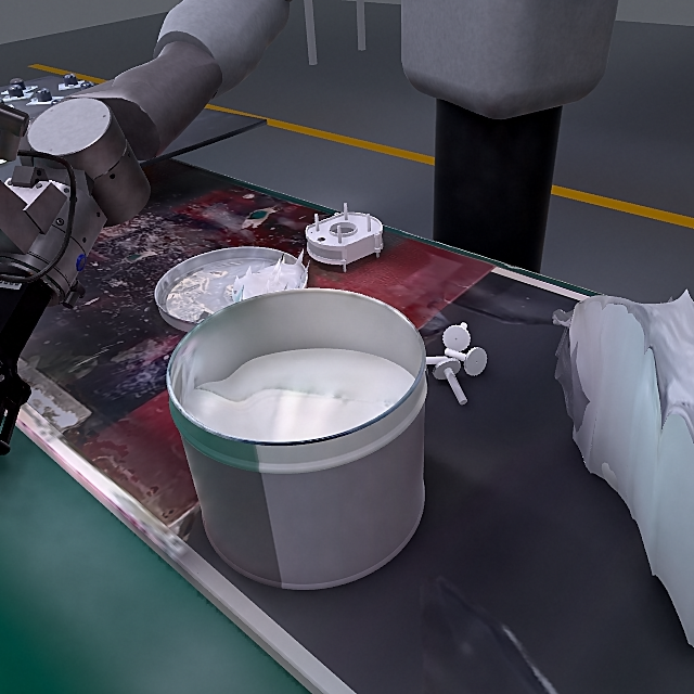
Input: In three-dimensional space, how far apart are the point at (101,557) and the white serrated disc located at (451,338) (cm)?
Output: 27.6
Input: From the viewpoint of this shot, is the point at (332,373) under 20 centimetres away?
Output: no
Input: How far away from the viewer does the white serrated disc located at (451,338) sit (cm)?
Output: 48.1
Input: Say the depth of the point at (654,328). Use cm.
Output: 32.9
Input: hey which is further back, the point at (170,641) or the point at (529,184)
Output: point at (529,184)
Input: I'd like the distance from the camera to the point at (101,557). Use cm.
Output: 36.5
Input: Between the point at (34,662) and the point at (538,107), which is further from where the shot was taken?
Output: point at (538,107)
